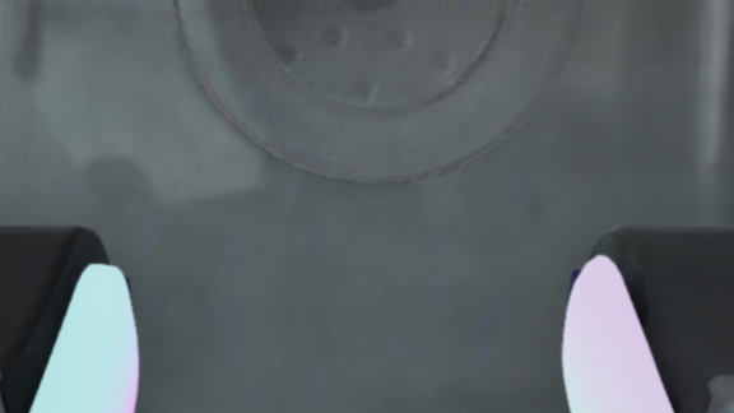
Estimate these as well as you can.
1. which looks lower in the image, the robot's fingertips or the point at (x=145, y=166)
The robot's fingertips.
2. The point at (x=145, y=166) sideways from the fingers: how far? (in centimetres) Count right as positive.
-2.9
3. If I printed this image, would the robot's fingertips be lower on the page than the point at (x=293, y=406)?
Nope.
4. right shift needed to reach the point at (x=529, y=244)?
Yep.
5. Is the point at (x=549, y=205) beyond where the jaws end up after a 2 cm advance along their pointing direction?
Yep.
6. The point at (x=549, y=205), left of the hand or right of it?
right
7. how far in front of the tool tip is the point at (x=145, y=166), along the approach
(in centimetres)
5.2
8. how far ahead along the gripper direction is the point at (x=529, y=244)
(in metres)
0.045
